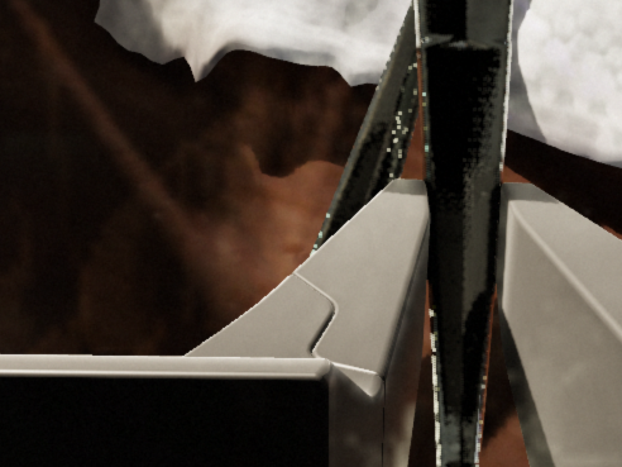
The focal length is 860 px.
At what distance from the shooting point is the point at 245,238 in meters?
0.171

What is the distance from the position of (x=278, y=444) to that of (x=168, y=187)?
0.452ft

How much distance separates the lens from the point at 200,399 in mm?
37

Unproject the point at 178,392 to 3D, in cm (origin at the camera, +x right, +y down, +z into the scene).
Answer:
(-0.5, 0.6, 3.6)

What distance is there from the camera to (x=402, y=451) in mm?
83

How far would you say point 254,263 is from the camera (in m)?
0.171

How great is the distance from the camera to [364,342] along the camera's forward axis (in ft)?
0.211

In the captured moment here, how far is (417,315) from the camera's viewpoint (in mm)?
87

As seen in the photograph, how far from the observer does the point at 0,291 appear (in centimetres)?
17.9

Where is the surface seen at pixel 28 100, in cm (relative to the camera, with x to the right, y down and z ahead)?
(-5.4, -2.6, 17.4)

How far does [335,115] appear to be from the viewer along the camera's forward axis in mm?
165

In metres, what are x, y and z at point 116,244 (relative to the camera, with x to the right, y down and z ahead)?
(-0.037, 0.002, 0.174)

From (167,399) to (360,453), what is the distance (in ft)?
0.055

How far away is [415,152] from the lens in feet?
0.537
